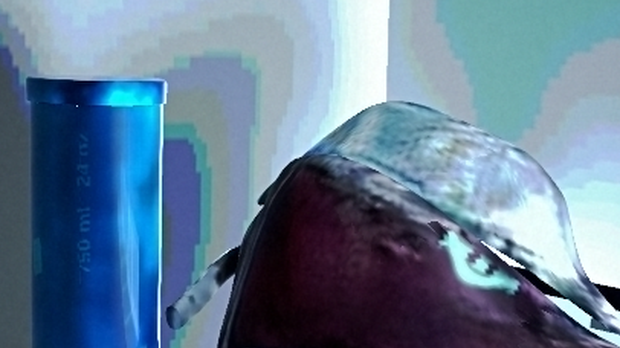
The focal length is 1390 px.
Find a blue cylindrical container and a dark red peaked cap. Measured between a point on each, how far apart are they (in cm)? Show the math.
Blue cylindrical container: at (100, 153), depth ≈ 72.7 cm
Dark red peaked cap: at (310, 263), depth ≈ 72.2 cm
Gap across the image ≈ 12.4 cm
Depth gap = 72.7 − 72.2 = 0.5 cm
Straight-line distance = √(gap across the image² + depth gap²) = √(12.4² + 0.5²) = 12.4 cm
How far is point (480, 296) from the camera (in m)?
0.717
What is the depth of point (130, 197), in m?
0.738
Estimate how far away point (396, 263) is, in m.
0.706
